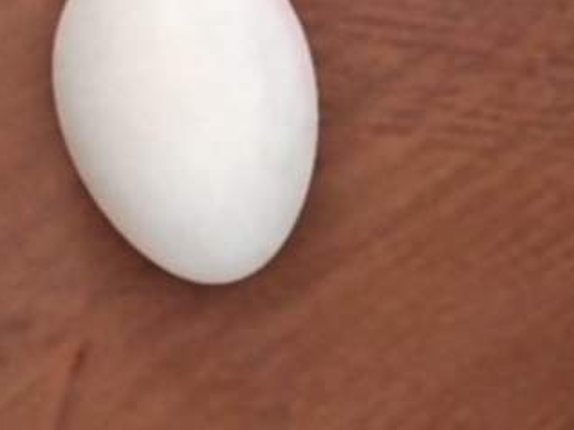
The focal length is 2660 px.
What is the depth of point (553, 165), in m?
0.450
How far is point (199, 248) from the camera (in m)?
0.414
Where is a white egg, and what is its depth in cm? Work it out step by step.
Position in the image: (177, 159)
Edges: (56, 108), (317, 108)
Size in the image = 317 - 56 = 261 px
True size ≈ 4.2 cm
Distance from the camera = focal length * true size / size in the image = 2660 * 4.2 / 261 = 42.8 cm
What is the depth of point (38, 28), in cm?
46.3
